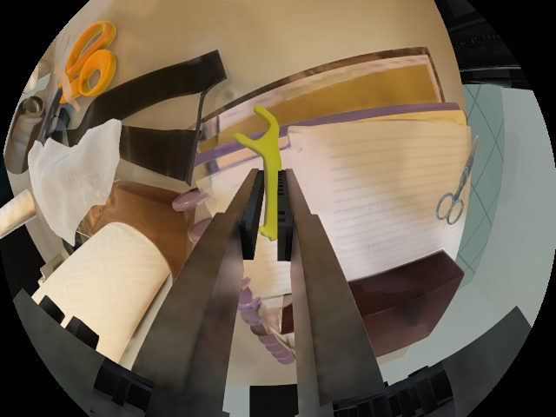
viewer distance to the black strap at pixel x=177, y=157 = 10.3 centimetres
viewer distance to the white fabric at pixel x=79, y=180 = 9.5 centimetres
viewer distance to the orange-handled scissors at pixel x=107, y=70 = 8.0 centimetres
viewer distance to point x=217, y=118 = 11.0 centimetres
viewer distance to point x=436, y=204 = 12.3 centimetres
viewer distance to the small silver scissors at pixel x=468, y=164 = 10.3 centimetres
